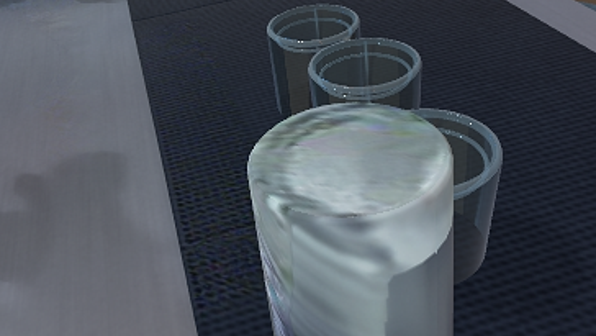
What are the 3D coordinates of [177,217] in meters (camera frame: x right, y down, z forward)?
(-0.090, 0.037, 0.455)

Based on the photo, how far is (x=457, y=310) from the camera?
0.361 meters

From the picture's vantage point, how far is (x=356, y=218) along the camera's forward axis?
220mm

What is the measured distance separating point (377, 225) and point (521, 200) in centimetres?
24.7

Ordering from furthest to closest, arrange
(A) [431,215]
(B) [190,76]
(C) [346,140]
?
(B) [190,76]
(C) [346,140]
(A) [431,215]

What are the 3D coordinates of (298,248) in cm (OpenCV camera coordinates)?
(0.0, 3.1, 23.4)

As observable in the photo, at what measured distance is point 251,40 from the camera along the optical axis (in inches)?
27.34

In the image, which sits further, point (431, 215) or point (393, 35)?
point (393, 35)

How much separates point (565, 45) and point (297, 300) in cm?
47.4

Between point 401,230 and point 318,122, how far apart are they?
0.071m

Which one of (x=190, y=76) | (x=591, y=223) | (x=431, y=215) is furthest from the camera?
(x=190, y=76)

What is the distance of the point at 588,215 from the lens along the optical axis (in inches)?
16.28

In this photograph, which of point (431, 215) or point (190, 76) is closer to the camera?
point (431, 215)

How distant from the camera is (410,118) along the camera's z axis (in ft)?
0.877

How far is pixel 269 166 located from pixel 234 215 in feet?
0.677

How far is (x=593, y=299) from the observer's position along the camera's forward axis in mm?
358

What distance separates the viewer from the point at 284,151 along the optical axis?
0.257 m

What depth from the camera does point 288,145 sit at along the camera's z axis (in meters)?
0.261

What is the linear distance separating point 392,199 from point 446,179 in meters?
0.024

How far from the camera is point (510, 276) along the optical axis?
0.378 metres

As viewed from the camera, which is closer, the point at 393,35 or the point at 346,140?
the point at 346,140

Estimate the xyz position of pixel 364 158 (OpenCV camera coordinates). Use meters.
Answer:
(0.027, -0.004, 0.248)
